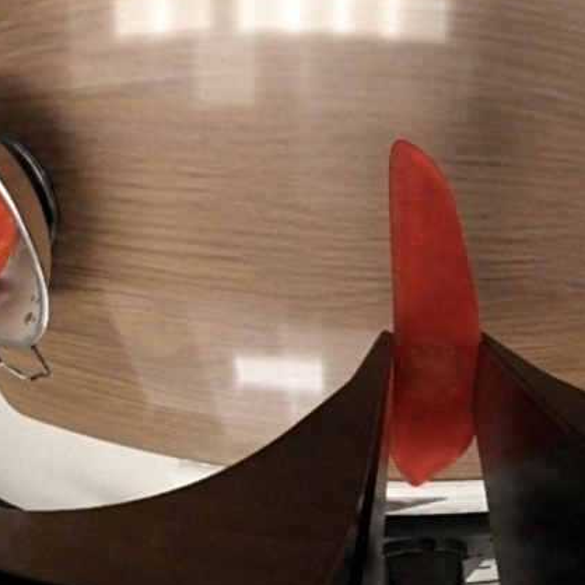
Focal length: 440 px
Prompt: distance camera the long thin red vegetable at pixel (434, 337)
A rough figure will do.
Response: It's 0.10 m away.

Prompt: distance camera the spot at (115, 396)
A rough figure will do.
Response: It's 0.23 m away.

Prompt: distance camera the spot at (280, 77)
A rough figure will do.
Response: It's 0.11 m away.

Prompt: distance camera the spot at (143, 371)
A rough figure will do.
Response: It's 0.21 m away.

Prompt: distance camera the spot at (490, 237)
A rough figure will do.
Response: It's 0.13 m away.

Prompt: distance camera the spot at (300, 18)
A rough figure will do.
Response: It's 0.10 m away.

